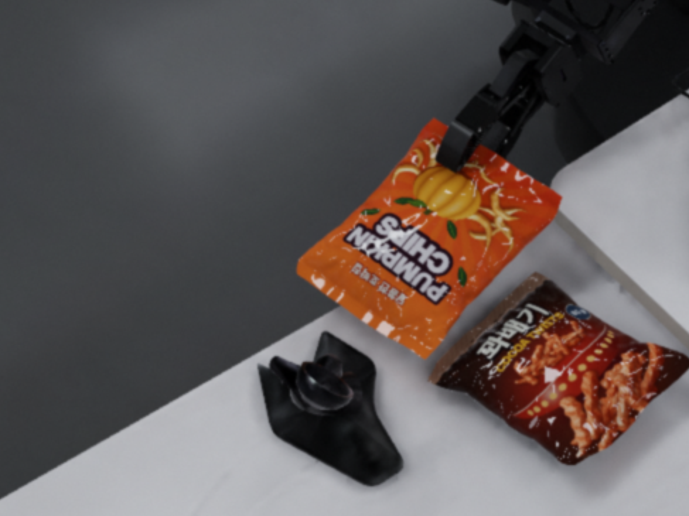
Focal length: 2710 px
camera to the brown patterned snack bag at (515, 355) distance pls

Around 255 centimeters

What's the distance from my viewpoint to the black scanner stand at (299, 406)?

Around 252 centimeters

Can you measure the orange snack bag at (401, 290) to the brown patterned snack bag at (515, 355)?

Around 13 centimeters

Which one is deeper in the image, the surface at (197, 211) or the surface at (340, 495)?

The surface at (197, 211)

Please compute the straight-line distance between the surface at (624, 269) and the black scanner stand at (299, 406).

Around 36 centimeters

Tell me how far into the scene the surface at (624, 269) sits, measured from the camera.

Around 263 centimeters

